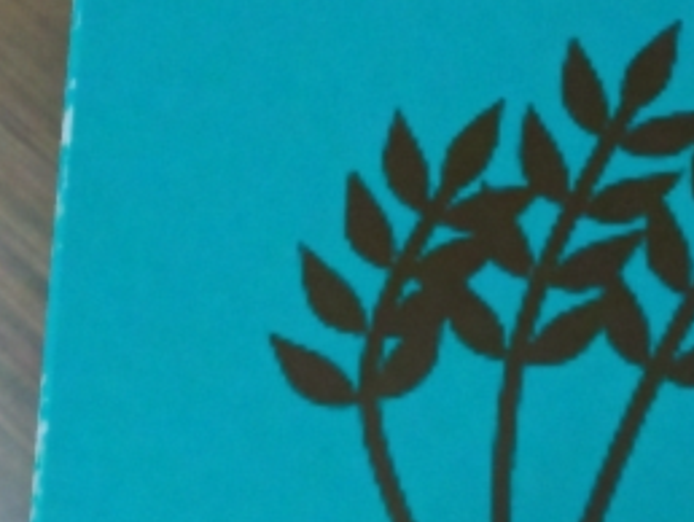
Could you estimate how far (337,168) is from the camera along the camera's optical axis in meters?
0.148

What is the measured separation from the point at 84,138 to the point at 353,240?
2.3cm

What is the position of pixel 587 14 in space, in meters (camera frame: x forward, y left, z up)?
(0.150, -0.019, 0.019)

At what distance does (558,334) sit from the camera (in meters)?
0.141

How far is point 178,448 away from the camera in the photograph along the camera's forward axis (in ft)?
0.464

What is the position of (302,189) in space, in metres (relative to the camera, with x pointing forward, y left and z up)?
(0.148, 0.003, 0.005)

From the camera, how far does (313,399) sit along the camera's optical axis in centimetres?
14.2

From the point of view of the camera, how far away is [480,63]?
0.491ft

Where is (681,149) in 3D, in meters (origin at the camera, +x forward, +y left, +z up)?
(0.145, -0.025, 0.008)

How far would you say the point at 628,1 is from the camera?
150 millimetres

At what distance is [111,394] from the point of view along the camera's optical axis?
0.144 m

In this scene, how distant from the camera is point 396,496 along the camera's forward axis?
13.8 centimetres

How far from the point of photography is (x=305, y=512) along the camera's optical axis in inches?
5.45
